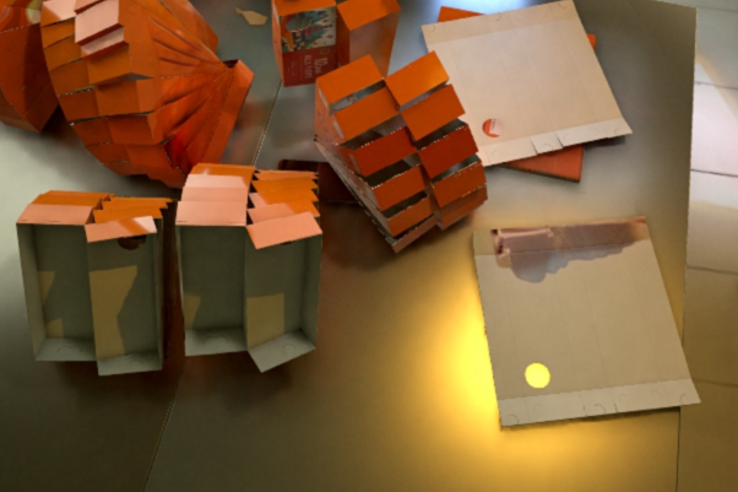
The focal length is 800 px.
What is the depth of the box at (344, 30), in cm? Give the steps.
Real size ≈ 20.1 cm
Endpoints: (273, 37), (397, 26)
Size in pixels = √((397 - 273)² + (37 - 26)²) = 124 px
Depth = focal length · real size / size in pixels = 800 · 20.1 / 124 = 129.7 cm
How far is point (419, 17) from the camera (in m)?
1.659
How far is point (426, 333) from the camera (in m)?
1.346
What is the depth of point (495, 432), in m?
1.273
